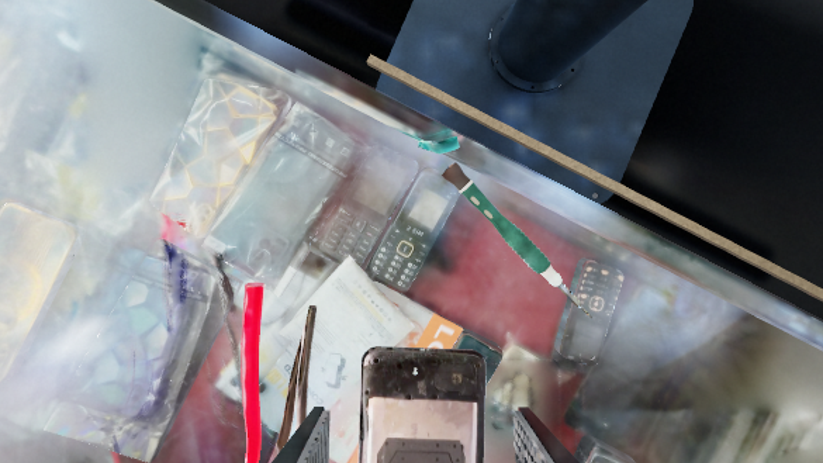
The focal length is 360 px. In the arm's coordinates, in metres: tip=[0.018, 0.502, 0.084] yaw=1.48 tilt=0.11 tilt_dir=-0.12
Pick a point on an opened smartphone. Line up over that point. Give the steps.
Opened smartphone: at (414, 444)
Going straight down, the gripper lands at: (418, 386)
Gap right in the image ≈ -0.003 m
Gap up in the image ≈ -0.032 m
Image right, in the arm's axes = (cos(yaw), sin(yaw)) = (cos(1.48), sin(1.48)) = (0.091, 0.996)
Image up, in the arm's axes = (-sin(yaw), cos(yaw)) = (-0.996, 0.091)
Move = gap right × image right + gap up × image up = -0.003 × (0.091, 0.996) + (-0.032) × (-0.996, 0.091) = (0.032, -0.006) m
Target = tip + move = (0.018, 0.502) + (0.032, -0.006) = (0.050, 0.496) m
Length of the move = √(0.032² + (-0.006)²) = 0.033 m
Lined up before moving (within 0.02 m)? 0.033 ≥ 0.02, so no
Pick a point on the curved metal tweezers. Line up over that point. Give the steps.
Curved metal tweezers: at (303, 358)
Going straight down, the gripper lands at: (418, 386)
Gap right in the image ≈ -0.068 m
Gap up in the image ≈ 0.015 m
Image right, in the arm's axes = (cos(yaw), sin(yaw)) = (cos(1.48), sin(1.48)) = (0.091, 0.996)
Image up, in the arm's axes = (-sin(yaw), cos(yaw)) = (-0.996, 0.091)
Move = gap right × image right + gap up × image up = -0.068 × (0.091, 0.996) + 0.015 × (-0.996, 0.091) = (-0.021, -0.066) m
Target = tip + move = (0.018, 0.502) + (-0.021, -0.066) = (-0.003, 0.436) m
Length of the move = √((-0.021)² + (-0.066)²) = 0.069 m
Lined up before moving (within 0.02 m)? 0.069 ≥ 0.02, so no
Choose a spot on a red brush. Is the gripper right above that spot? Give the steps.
Red brush: at (253, 327)
Going straight down, the gripper lands at: (418, 386)
Gap right in the image ≈ -0.095 m
Gap up in the image ≈ 0.035 m
Image right, in the arm's axes = (cos(yaw), sin(yaw)) = (cos(1.48), sin(1.48)) = (0.091, 0.996)
Image up, in the arm's axes = (-sin(yaw), cos(yaw)) = (-0.996, 0.091)
Move = gap right × image right + gap up × image up = -0.095 × (0.091, 0.996) + 0.035 × (-0.996, 0.091) = (-0.044, -0.091) m
Target = tip + move = (0.018, 0.502) + (-0.044, -0.091) = (-0.026, 0.411) m
Length of the move = √((-0.044)² + (-0.091)²) = 0.101 m
Lined up (within 0.02 m)? 0.101 ≥ 0.02, so no
